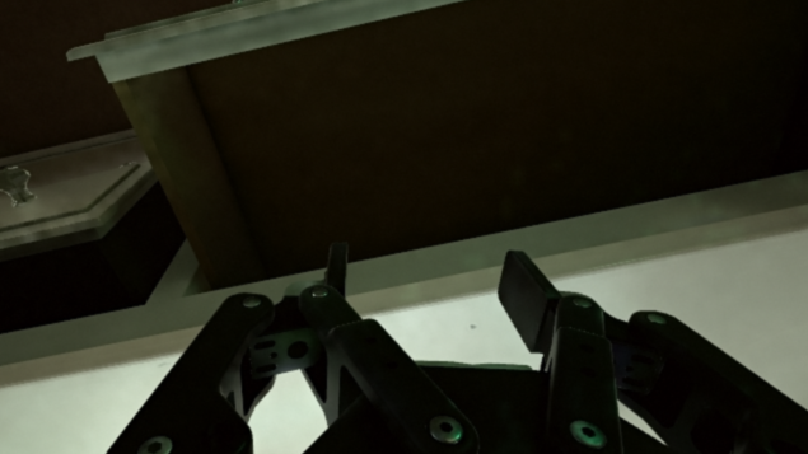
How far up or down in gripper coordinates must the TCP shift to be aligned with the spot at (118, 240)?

Down by 6.8 cm.

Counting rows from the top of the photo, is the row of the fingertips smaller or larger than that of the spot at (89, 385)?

Smaller.

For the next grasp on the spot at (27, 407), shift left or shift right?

Left.

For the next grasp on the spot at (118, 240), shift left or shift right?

Left.

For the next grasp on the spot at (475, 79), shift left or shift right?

Right.

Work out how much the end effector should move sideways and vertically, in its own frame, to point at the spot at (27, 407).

Left by 24.6 cm, down by 13.6 cm.

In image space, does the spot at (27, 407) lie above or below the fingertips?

Below.

